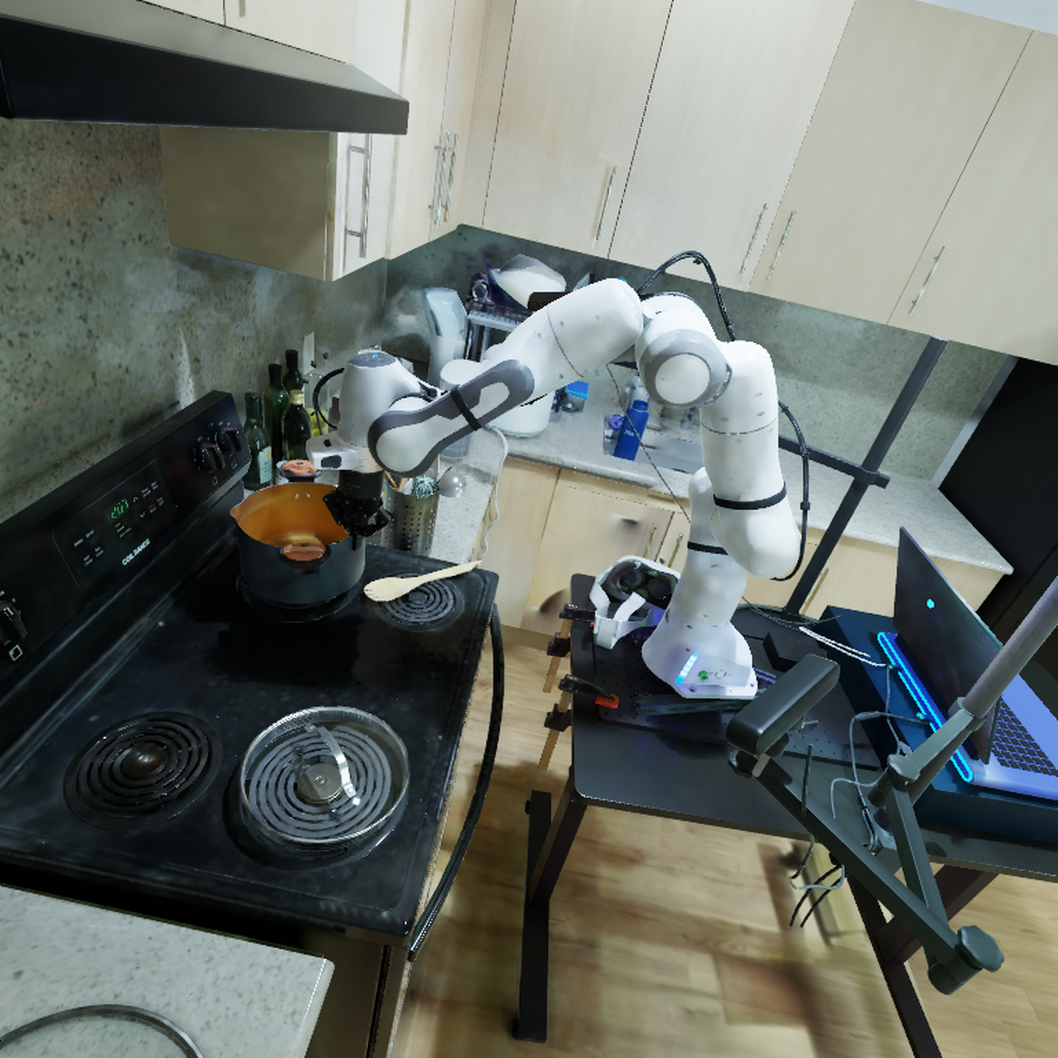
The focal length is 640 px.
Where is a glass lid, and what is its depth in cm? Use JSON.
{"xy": [351, 787], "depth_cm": 85.1}
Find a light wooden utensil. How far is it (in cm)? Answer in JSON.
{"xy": [382, 593], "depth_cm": 125.9}
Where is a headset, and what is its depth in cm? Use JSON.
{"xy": [638, 576], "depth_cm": 142.8}
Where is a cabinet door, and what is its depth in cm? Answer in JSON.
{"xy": [365, 154], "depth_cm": 103.7}
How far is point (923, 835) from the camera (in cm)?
106.5
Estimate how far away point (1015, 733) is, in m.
1.158
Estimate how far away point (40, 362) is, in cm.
89.8
